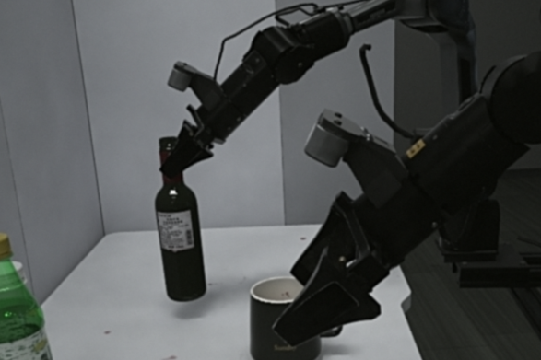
Would a ruler show the wine bottle at (x=180, y=250) as wider than 3 centimetres?
[a] No
[b] Yes
Answer: b
Looking at this picture, how long is the wine bottle at (x=180, y=250)?
[a] 29 centimetres
[b] 18 centimetres
[c] 11 centimetres
[d] 46 centimetres
Answer: b
